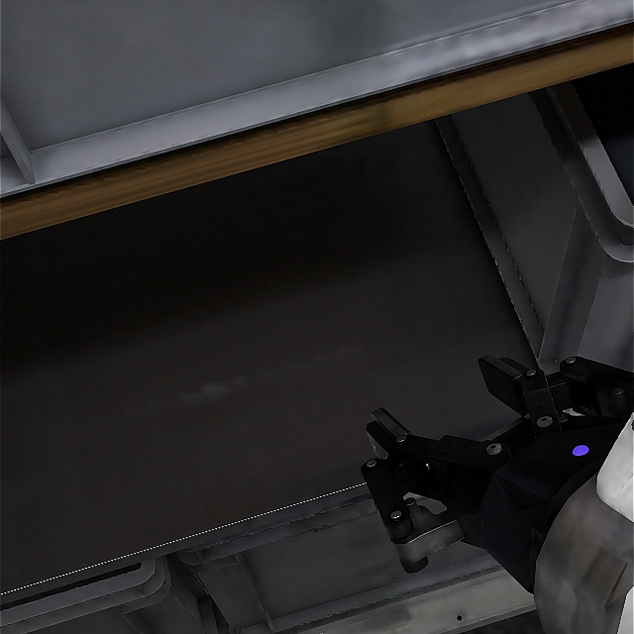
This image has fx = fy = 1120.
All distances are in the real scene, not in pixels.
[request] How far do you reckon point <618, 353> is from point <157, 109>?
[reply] Roughly 539 millimeters
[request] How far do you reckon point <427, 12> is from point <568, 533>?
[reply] Roughly 221 millimeters
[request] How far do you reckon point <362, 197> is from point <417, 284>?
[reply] Roughly 111 millimeters
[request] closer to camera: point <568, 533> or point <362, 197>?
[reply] Point <568, 533>
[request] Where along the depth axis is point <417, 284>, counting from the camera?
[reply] Roughly 1040 millimeters
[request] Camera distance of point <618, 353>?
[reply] Roughly 894 millimeters
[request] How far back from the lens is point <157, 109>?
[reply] Roughly 467 millimeters
